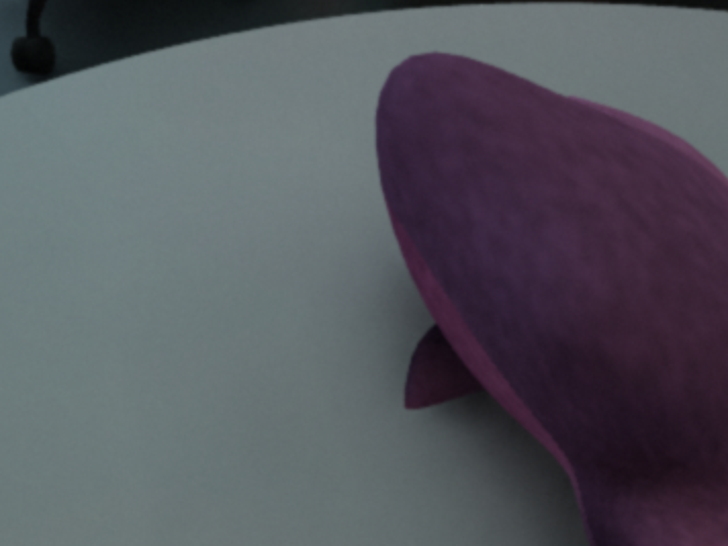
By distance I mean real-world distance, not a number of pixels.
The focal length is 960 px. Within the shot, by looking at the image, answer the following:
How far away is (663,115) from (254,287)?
12.0 centimetres

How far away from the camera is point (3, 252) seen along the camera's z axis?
0.223 metres

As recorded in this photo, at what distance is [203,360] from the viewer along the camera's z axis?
0.196 m

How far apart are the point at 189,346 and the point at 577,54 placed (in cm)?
14.8

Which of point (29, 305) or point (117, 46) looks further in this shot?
point (117, 46)

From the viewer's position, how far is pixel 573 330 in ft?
0.410

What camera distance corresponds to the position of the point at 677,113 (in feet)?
0.836

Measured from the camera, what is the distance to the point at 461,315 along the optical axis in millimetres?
151

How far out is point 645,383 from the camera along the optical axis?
0.407 ft

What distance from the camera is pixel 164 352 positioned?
0.198 metres

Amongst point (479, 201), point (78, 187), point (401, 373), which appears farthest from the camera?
point (78, 187)

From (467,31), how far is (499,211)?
0.530 feet

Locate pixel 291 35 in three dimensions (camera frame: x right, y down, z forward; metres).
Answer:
(-0.022, -0.071, 0.292)

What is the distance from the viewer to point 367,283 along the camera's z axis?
21.1 centimetres

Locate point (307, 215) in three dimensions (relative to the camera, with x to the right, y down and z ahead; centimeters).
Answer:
(-1.3, -1.3, 22.9)

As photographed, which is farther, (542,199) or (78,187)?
(78,187)

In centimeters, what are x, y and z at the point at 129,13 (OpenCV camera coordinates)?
(-40.8, -45.1, 168.7)

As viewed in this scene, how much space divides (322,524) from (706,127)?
150mm

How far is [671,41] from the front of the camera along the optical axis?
0.281m

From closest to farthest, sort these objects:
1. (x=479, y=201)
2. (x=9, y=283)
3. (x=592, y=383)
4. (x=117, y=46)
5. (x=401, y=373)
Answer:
1. (x=592, y=383)
2. (x=479, y=201)
3. (x=401, y=373)
4. (x=9, y=283)
5. (x=117, y=46)

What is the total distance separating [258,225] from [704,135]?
0.116m

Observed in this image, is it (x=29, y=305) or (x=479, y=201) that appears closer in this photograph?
(x=479, y=201)
